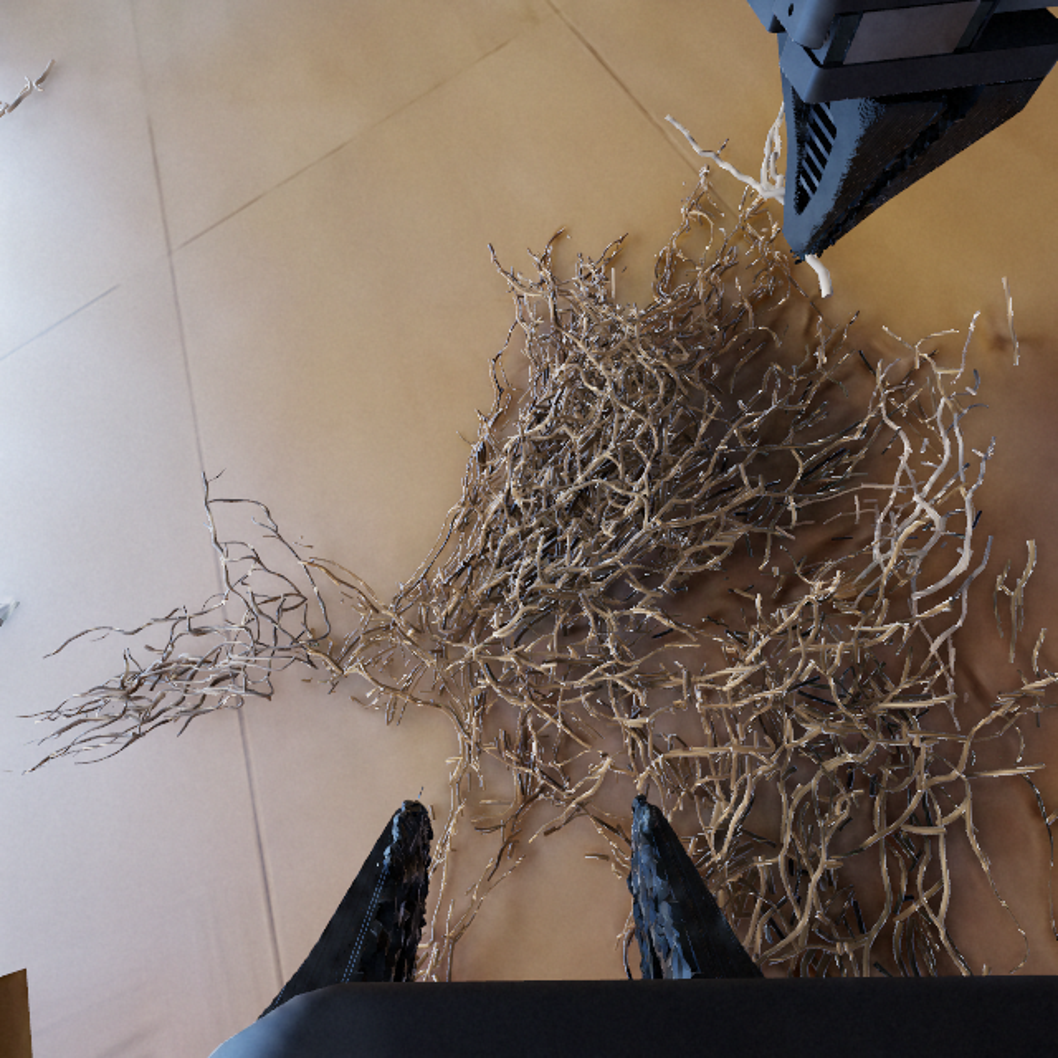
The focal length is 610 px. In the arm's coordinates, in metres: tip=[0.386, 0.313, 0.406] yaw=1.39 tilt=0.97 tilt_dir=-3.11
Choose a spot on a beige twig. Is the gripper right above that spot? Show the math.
Beige twig: at (766, 189)
Where the gripper would land: (680, 785)
Gap right in the picture ~ 0.077 m
Gap up in the picture ~ 0.229 m
Picture right, in the arm's axes = (cos(yaw), sin(yaw)) = (cos(1.39), sin(1.39)) = (0.180, 0.984)
Picture up, in the arm's axes = (-sin(yaw), cos(yaw)) = (-0.984, 0.180)
Move = gap right * picture right + gap up * picture up = 0.077 * (0.180, 0.984) + 0.229 * (-0.984, 0.180) = (-0.211, 0.117) m
Goal = tip + move = (0.386, 0.313) + (-0.211, 0.117) = (0.175, 0.430) m
Length of the move = sqrt((-0.211)**2 + 0.117**2) = 0.241 m
Lined up (within 0.02 m)? 0.241 >= 0.02, so no
